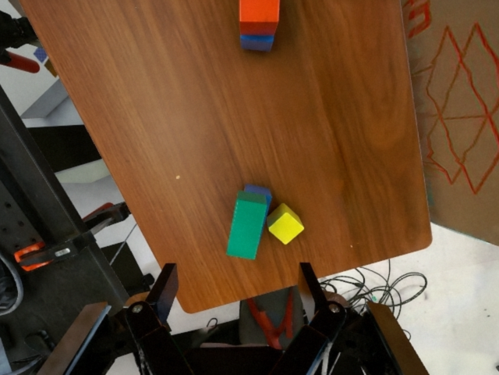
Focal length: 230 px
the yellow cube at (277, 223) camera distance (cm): 25
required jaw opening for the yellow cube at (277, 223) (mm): 39
